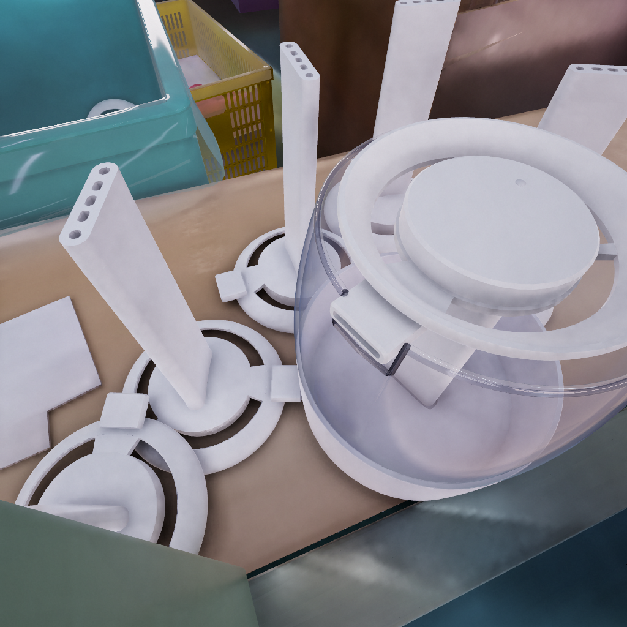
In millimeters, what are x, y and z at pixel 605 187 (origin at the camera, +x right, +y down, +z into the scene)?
(116, -50, 153)

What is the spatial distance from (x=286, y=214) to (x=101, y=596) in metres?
0.262

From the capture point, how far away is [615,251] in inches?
5.62

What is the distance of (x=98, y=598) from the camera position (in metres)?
0.062

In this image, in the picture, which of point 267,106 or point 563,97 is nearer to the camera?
point 563,97

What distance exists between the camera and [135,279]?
0.527 feet

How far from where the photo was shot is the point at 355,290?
128 mm

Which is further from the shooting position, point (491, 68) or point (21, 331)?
point (491, 68)

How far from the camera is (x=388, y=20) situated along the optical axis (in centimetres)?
75.7

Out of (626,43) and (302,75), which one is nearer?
(302,75)

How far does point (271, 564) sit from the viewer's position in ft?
0.757

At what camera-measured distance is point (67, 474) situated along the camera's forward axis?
0.223 metres

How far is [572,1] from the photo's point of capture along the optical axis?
28.74 inches

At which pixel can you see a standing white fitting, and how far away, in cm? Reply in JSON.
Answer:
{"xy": [278, 253], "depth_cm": 32.8}

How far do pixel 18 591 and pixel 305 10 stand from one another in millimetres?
1241

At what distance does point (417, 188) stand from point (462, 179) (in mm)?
19

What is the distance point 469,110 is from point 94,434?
0.892 m

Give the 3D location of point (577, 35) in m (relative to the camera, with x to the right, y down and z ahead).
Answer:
(0.554, -0.584, 0.808)
